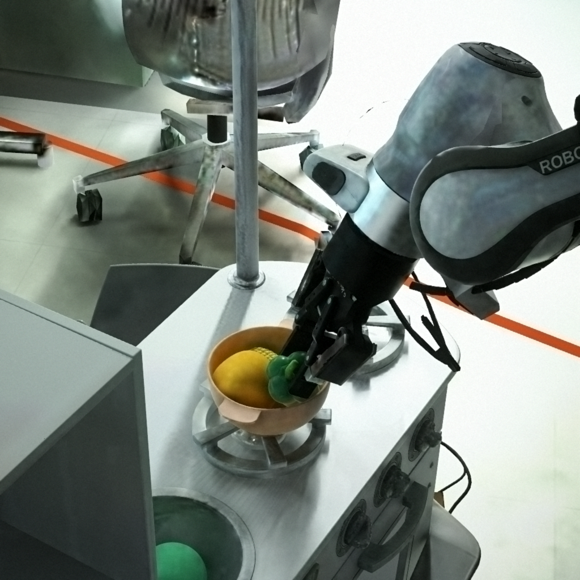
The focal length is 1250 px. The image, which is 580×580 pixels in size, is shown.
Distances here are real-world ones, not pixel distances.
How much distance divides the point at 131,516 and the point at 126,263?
2.121m

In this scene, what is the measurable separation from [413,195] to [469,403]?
5.614 ft

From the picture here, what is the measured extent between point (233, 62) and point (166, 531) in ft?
1.522

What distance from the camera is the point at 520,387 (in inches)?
103.29

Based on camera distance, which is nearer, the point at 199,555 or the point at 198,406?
the point at 199,555

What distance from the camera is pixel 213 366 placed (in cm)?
120.0

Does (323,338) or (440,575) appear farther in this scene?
(440,575)

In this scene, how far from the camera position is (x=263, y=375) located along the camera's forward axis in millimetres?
1156

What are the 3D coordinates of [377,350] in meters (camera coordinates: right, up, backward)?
(0.093, -0.065, -1.326)

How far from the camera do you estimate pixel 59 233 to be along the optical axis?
300.9 cm

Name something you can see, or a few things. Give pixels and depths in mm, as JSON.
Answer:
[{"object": "oven knob", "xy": [401, 480], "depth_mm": 1233}]

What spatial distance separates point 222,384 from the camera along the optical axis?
3.790 ft

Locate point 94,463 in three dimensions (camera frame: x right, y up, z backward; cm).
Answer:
(-12.8, -11.4, -82.0)

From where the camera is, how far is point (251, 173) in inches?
52.18

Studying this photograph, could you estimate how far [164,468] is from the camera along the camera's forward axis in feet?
3.892

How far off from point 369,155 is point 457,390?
1590mm

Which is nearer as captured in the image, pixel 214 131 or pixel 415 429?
pixel 415 429

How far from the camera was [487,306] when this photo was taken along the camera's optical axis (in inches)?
41.65
